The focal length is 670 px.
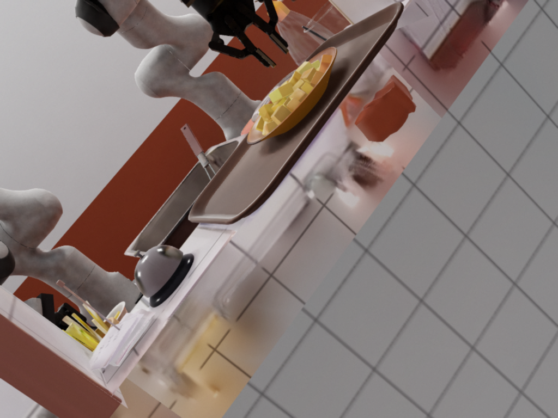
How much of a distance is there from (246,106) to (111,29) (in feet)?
1.509

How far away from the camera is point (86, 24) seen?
57.37 inches

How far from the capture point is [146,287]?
0.920 meters

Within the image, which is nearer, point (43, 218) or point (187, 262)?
point (187, 262)

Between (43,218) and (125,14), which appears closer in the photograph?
(125,14)

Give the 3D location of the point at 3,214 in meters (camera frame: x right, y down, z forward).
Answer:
(-0.651, 0.012, 1.585)

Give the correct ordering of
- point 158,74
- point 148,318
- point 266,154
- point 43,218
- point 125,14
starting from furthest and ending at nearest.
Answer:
1. point 158,74
2. point 43,218
3. point 125,14
4. point 266,154
5. point 148,318

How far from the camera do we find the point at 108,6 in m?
1.443

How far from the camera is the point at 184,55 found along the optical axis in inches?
68.81

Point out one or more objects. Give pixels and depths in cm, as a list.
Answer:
- brown serving tray [221, 201]: 103.9 cm
- reddish-brown chunk [386, 117]: 115.9 cm
- steel service bell [155, 284]: 91.4 cm
- paper receipts [125, 338]: 87.3 cm
- potato cube [280, 94]: 97.9 cm

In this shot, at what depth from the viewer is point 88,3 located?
142.4 cm

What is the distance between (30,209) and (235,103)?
1.937 feet

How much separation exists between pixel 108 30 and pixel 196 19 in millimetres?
336

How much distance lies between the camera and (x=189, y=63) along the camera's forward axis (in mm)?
1772

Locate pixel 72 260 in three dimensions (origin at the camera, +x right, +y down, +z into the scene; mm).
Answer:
(-513, 129, 1664)

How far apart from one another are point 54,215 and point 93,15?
1.631 ft

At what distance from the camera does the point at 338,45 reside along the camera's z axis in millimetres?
1129

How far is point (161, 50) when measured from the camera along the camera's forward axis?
1748mm
